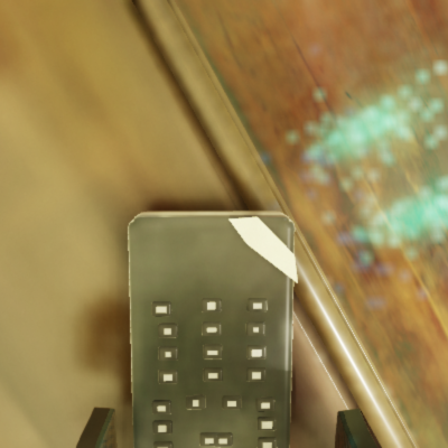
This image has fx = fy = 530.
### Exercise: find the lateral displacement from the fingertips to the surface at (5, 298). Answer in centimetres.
left by 8.0

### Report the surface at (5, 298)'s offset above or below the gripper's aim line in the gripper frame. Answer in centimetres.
up by 4.0

